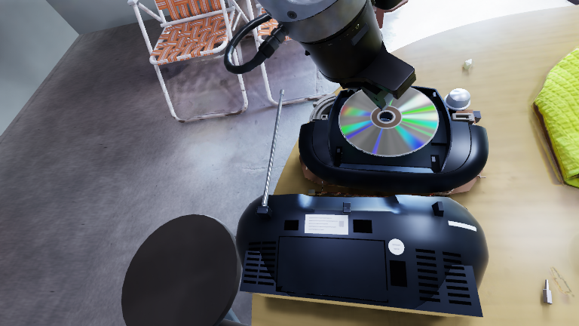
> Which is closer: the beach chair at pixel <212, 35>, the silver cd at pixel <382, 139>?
silver cd
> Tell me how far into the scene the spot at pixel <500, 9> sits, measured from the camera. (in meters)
1.57
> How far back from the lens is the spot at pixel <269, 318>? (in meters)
0.31
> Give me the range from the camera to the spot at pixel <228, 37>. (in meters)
1.39
